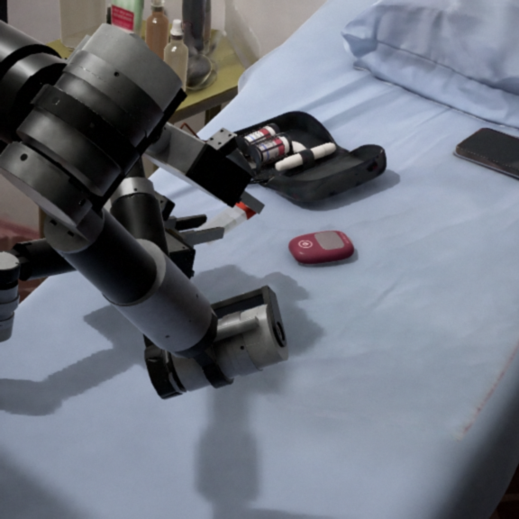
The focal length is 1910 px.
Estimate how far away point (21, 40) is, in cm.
160.1
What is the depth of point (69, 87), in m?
1.54
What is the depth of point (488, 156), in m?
2.61
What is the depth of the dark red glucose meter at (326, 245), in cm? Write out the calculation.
Real size ~ 8.1 cm
Endpoints: (290, 251), (353, 242)
Size in pixels = sqrt((353 - 290)**2 + (251 - 242)**2) = 64 px
Depth = focal length * real size / size in pixels = 1910 * 8.1 / 64 = 241.7 cm
